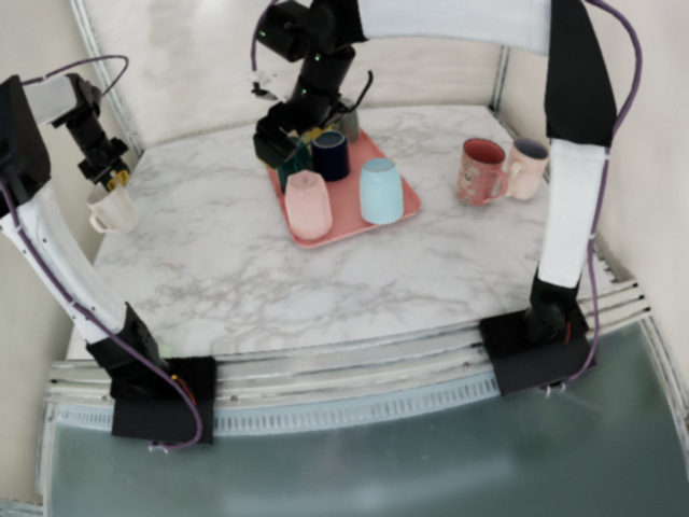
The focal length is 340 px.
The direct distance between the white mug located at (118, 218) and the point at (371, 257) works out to 518 mm.
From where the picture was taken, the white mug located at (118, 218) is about 578 mm away.
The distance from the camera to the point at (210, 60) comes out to 772 mm.
